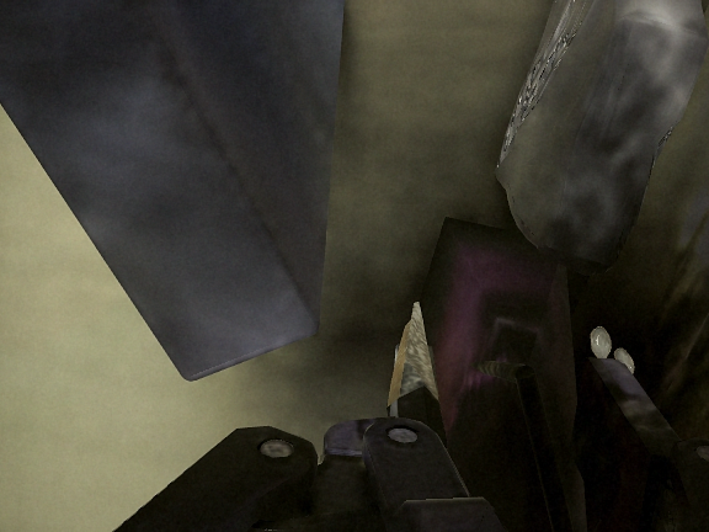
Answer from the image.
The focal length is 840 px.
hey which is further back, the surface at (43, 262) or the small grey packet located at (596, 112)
the surface at (43, 262)
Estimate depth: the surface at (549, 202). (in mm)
185 millimetres
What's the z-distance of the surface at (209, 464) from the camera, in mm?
111 millimetres
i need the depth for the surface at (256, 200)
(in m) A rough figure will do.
0.07 metres
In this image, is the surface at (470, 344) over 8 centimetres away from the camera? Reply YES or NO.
YES
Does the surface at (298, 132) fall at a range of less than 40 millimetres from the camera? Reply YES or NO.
NO
